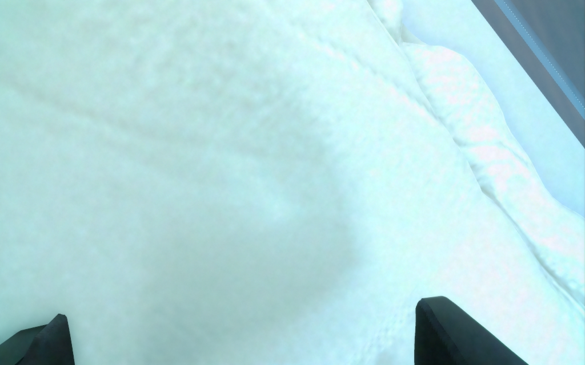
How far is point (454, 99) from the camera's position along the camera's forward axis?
12.1 centimetres

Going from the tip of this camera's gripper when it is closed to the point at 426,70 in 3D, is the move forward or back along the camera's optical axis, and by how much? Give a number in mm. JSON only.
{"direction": "forward", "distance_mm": 29}

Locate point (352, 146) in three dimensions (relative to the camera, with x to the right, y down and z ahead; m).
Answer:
(0.009, -0.005, 0.097)

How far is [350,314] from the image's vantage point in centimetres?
10.4

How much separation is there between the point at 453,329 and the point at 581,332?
0.224ft

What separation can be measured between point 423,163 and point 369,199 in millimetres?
12

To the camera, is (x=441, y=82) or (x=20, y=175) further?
(x=441, y=82)

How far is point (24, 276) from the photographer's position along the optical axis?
3.09 inches

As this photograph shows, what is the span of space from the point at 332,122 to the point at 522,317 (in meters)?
0.06

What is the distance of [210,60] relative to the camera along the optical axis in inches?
3.28

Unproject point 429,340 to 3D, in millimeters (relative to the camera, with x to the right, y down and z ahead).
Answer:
(16, 19, 74)

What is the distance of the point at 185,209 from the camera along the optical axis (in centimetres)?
8.6

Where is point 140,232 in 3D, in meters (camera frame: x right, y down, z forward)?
(-0.020, 0.007, 0.084)

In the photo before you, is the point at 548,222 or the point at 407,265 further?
the point at 548,222

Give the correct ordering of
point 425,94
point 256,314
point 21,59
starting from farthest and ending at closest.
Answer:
point 425,94 > point 256,314 > point 21,59

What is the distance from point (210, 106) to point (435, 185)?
4.3 cm

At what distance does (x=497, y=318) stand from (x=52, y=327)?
0.266 ft

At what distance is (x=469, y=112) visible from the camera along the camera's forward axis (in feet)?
0.41

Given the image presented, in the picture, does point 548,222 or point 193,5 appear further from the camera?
point 548,222

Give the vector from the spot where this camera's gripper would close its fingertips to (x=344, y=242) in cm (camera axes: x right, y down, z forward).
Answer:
(1.4, -1.3, 1.0)

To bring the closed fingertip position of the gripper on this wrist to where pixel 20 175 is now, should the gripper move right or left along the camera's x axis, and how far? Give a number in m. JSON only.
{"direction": "left", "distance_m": 0.027}

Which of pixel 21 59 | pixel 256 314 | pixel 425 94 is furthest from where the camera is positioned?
pixel 425 94

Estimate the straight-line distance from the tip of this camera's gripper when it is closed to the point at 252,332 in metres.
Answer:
0.006

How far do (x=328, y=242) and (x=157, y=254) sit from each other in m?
0.03

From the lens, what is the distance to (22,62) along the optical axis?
7.3 centimetres

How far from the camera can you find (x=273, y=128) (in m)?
0.09

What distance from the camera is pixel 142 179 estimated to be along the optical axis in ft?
0.27
